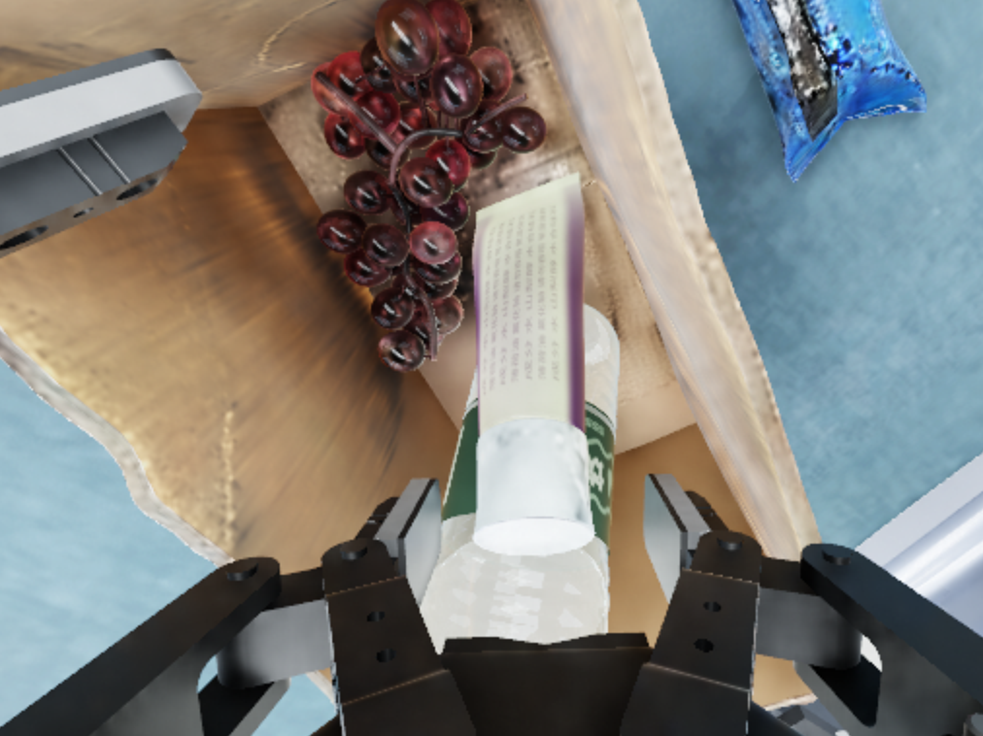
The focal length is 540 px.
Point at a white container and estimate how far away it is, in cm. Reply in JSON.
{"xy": [515, 237], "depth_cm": 21.1}
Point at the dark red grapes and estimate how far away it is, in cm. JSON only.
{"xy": [389, 129], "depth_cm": 20.5}
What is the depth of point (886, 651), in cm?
8.3
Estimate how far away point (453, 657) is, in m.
0.078
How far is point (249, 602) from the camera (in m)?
0.091
